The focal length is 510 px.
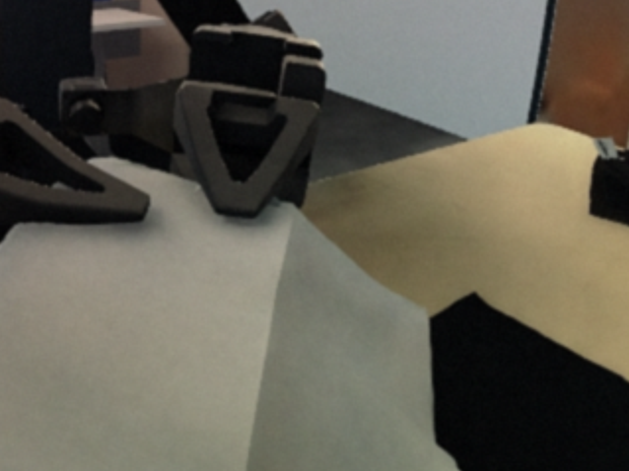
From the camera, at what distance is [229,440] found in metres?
0.103

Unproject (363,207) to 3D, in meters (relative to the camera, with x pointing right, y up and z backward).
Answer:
(0.054, 0.030, -0.560)

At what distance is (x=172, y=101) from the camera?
25.5 cm

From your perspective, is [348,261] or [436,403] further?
[436,403]

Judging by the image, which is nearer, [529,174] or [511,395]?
[511,395]

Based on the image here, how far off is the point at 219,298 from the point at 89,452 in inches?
2.48

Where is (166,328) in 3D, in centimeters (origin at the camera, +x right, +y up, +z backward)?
(-3.8, -2.4, -12.6)

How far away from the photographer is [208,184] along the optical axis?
7.28 inches

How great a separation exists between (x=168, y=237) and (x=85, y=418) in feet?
0.250

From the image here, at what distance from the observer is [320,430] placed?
127 mm

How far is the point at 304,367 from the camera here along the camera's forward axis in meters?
0.141

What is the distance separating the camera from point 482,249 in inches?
19.34

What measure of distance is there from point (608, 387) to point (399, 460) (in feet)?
0.857

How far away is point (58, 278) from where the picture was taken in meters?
0.124

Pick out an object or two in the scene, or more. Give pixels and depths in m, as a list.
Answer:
- folded white towel (137, 430): 0.098 m

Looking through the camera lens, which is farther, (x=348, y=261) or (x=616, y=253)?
(x=616, y=253)

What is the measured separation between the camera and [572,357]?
0.348m

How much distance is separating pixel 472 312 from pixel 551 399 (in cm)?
10.5
